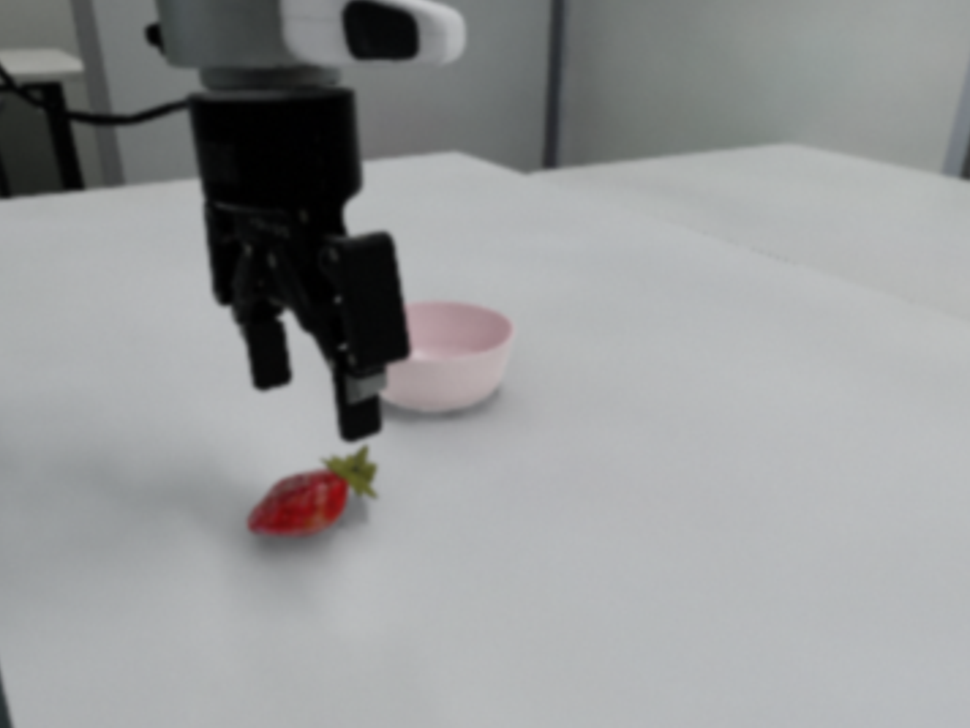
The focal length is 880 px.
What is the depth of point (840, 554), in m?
0.486
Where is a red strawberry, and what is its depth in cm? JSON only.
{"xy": [314, 503], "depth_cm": 47.9}
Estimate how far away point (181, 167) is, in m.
1.723
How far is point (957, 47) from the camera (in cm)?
136.5
